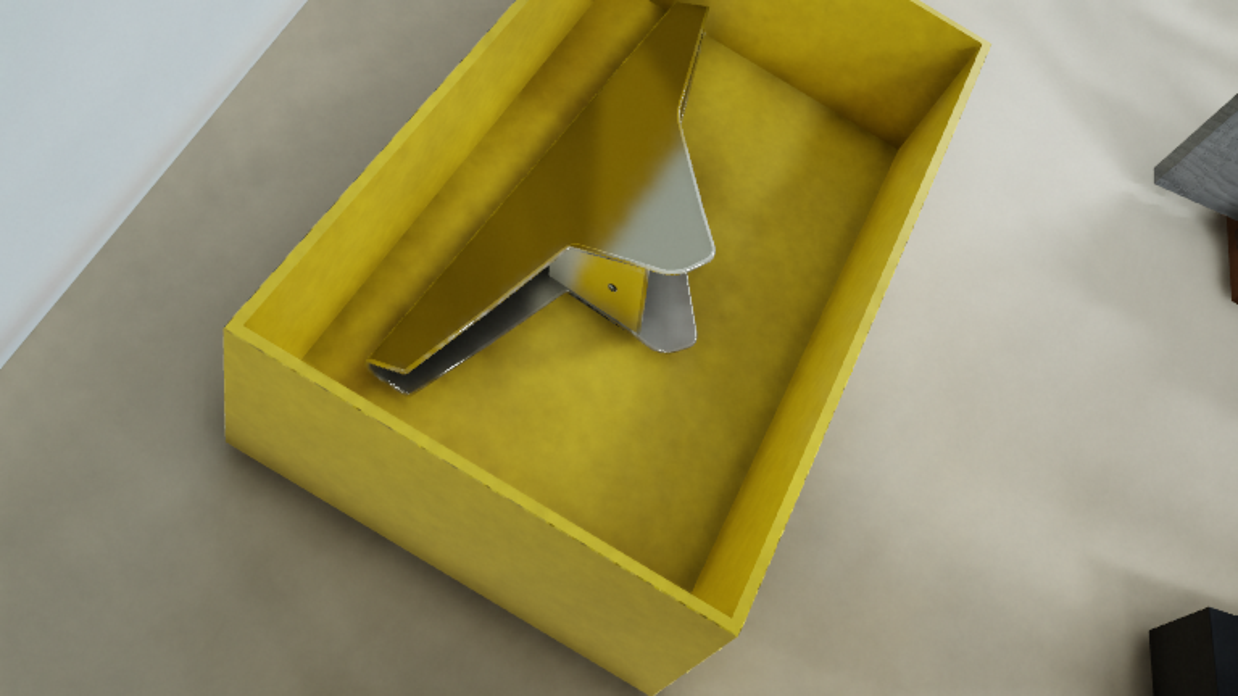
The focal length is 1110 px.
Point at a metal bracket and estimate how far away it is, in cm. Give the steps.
Pixel: (635, 248)
Endpoints: (524, 177), (696, 325)
Size in pixels = sqrt((696 - 524)^2 + (325 - 177)^2) = 227 px
Physical size ≈ 7.0 cm
Depth = focal length * physical size / size in pixels = 1110 * 7.0 / 227 = 34.2 cm
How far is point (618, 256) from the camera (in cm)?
31.5
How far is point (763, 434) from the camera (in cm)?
33.4
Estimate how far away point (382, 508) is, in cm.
27.5
